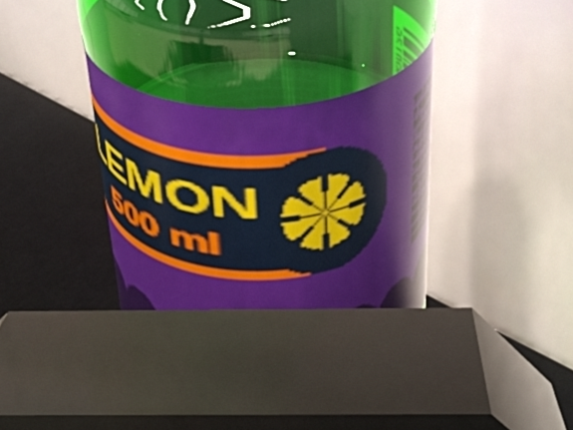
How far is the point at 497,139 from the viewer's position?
34.6 centimetres

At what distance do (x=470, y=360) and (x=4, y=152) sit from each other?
45.1 cm

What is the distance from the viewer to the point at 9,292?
40.3 centimetres

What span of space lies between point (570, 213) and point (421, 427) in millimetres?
316

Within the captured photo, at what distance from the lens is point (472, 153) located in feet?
1.167

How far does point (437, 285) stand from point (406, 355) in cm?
36.1

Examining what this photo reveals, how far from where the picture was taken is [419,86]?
20.6cm

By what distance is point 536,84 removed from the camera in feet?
1.072

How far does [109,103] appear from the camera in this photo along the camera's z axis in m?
0.204

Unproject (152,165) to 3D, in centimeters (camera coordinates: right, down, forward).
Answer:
(-2.2, -0.8, 20.3)

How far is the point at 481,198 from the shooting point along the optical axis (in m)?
0.362

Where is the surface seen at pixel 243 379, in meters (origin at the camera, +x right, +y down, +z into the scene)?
(-0.001, 0.005, 0.035)

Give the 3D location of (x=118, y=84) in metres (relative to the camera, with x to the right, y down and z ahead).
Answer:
(-0.027, -0.021, 0.199)

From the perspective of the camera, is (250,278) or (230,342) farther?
(250,278)

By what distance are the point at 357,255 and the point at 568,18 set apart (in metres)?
0.128

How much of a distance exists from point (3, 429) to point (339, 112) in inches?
6.38

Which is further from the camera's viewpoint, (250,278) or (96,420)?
(250,278)

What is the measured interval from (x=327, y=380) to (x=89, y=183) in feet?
1.393

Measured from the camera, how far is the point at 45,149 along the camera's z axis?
0.472 meters

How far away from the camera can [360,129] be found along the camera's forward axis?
198 millimetres
